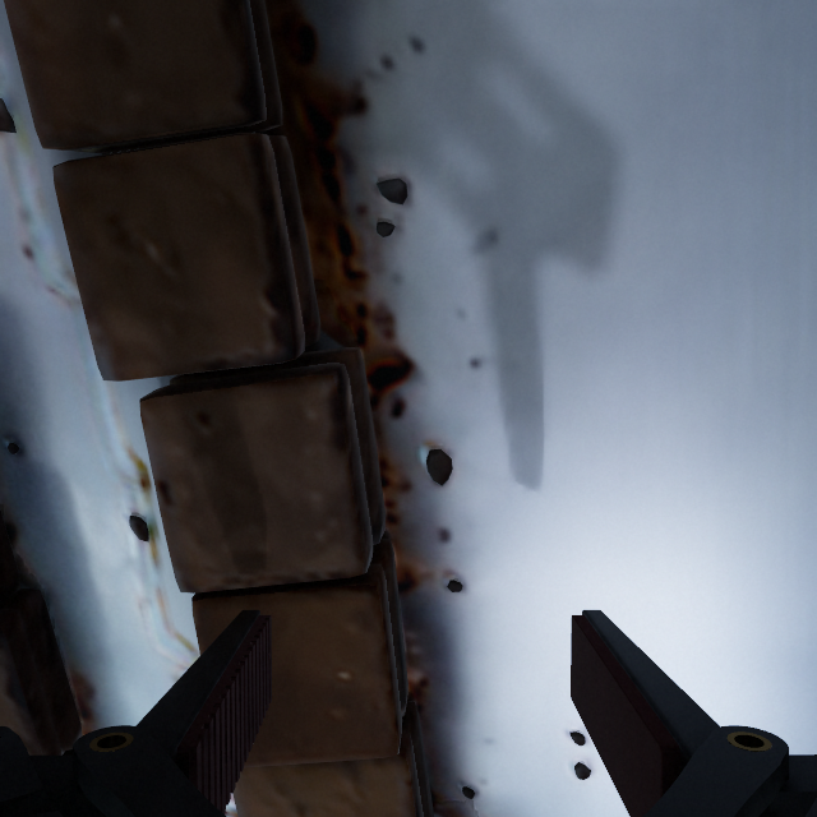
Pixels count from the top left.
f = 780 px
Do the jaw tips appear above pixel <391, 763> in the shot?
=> Yes
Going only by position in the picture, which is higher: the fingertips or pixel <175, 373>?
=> Pixel <175, 373>
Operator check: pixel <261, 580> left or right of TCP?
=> Left
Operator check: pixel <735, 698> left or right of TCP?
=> Right
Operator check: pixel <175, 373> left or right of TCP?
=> Left
